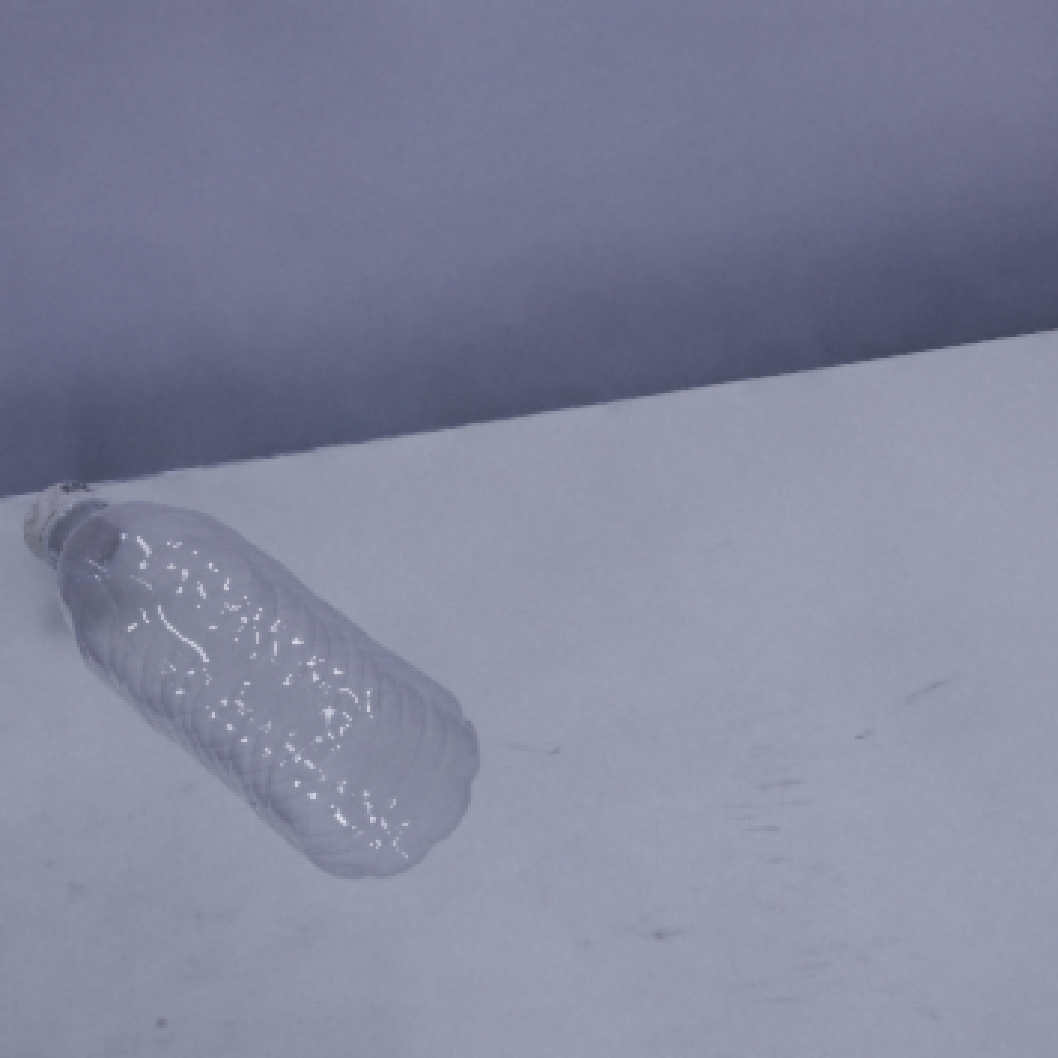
A grasp on the clear plastic bottle at (347, 794) requires a jaw opening of about 6 cm.
